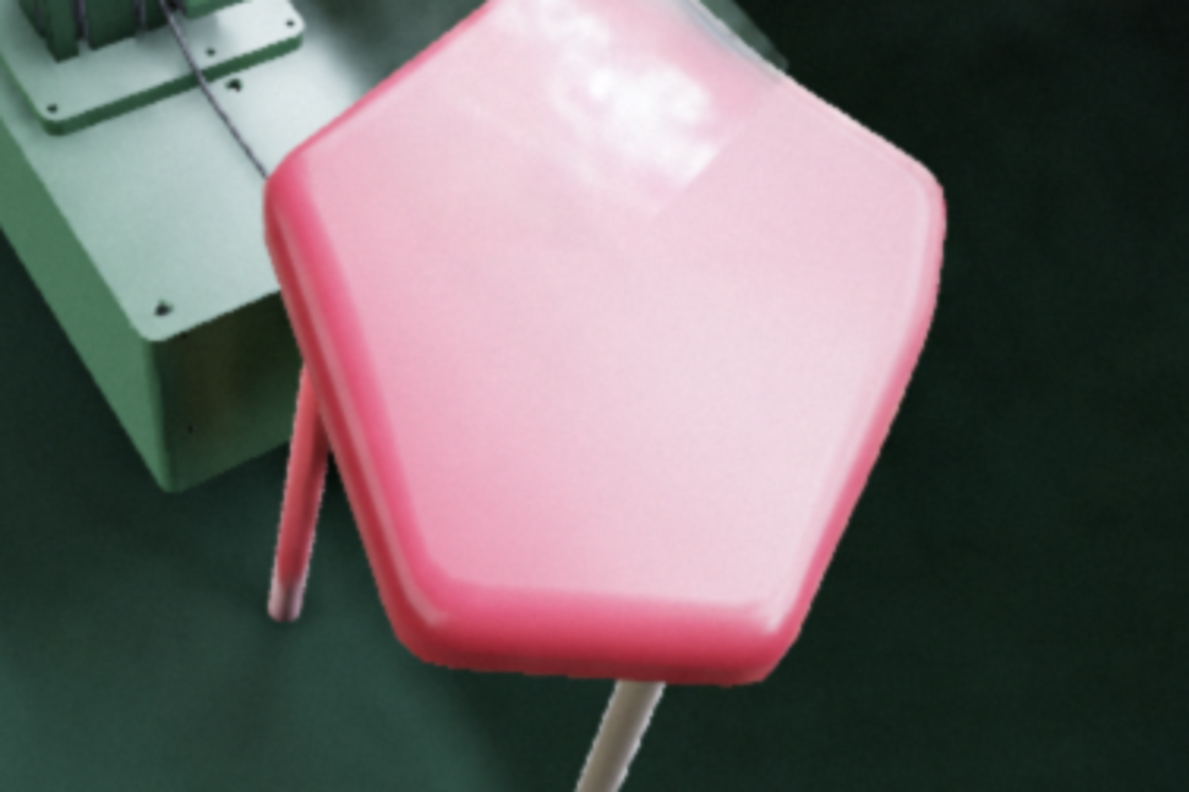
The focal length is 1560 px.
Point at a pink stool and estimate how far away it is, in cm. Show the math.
Location: (663, 263)
Edges: (300, 145), (810, 599)
Apparent size = sqrt((810 - 300)**2 + (599 - 145)**2) = 683 px
True size ~ 30.7 cm
Depth = focal length * true size / apparent size = 1560 * 30.7 / 683 = 70.1 cm
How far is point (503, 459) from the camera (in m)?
0.65
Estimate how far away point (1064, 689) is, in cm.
118.2
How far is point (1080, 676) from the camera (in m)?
1.19
